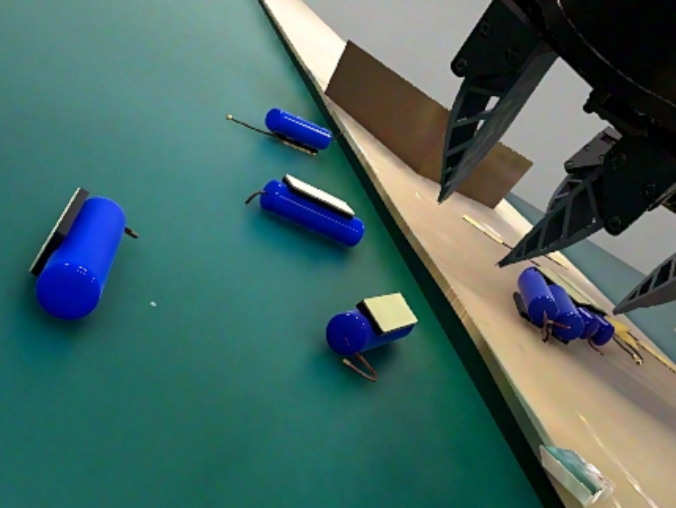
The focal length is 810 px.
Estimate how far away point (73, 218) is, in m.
0.25
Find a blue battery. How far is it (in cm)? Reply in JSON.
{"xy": [81, 253], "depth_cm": 23.5}
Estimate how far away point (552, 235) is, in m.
0.31
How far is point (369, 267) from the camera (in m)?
0.47
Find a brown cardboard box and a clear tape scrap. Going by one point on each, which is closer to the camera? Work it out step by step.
Brown cardboard box: at (404, 114), depth ≈ 79.7 cm
Clear tape scrap: at (591, 488), depth ≈ 28.7 cm
Compare the depths: 28.7 < 79.7
Closer: clear tape scrap
